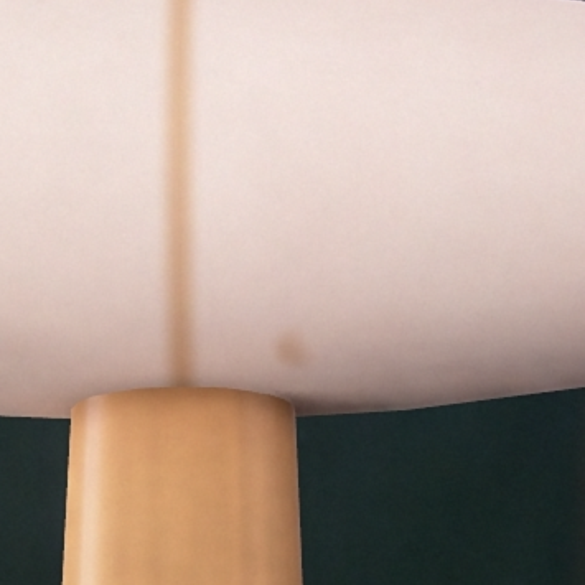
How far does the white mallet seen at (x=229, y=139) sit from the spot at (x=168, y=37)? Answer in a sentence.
Between the spot at (x=168, y=37) and the white mallet seen at (x=229, y=139), the distance is 11mm.

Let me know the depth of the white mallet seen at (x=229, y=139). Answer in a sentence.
The depth of the white mallet seen at (x=229, y=139) is 104mm.

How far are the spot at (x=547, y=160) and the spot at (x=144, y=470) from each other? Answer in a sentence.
Measured in 3D, the distance from the spot at (x=547, y=160) to the spot at (x=144, y=470) is 44mm.

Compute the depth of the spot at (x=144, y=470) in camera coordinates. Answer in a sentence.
The distance between the camera and the spot at (x=144, y=470) comes out to 111mm.

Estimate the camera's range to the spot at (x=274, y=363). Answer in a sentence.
From where the picture was taken, the spot at (x=274, y=363) is about 111mm away.

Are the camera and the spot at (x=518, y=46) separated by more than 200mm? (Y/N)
N

